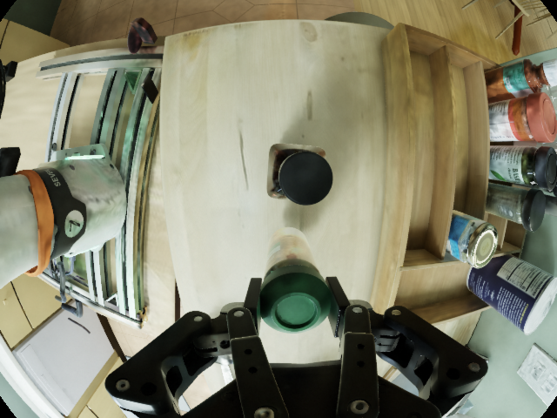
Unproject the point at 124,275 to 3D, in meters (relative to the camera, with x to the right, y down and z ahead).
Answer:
(-0.276, 0.119, 0.337)

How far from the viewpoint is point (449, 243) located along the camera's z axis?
215 mm

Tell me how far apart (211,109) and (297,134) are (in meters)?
0.100

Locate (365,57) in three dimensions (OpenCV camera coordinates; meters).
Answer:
(0.102, -0.179, 0.218)

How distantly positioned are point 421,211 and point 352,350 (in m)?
0.238

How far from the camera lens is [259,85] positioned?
0.745 feet

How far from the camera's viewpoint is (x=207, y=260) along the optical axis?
0.876 feet

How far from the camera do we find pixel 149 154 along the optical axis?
0.321 m

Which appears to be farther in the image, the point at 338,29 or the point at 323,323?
the point at 323,323

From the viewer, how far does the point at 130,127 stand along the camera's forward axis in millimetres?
288

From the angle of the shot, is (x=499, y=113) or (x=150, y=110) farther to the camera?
(x=150, y=110)

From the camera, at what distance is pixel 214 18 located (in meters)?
0.973

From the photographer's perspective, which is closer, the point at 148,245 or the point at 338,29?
the point at 338,29

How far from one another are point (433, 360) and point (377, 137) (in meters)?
0.230

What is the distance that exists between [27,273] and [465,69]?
24.51 inches

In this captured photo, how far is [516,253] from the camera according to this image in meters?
0.222

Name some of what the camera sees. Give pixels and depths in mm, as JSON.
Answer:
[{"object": "spice jar", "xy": [500, 120], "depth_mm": 168}, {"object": "dark canister", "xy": [504, 276], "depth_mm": 193}]

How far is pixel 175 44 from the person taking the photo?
0.701ft
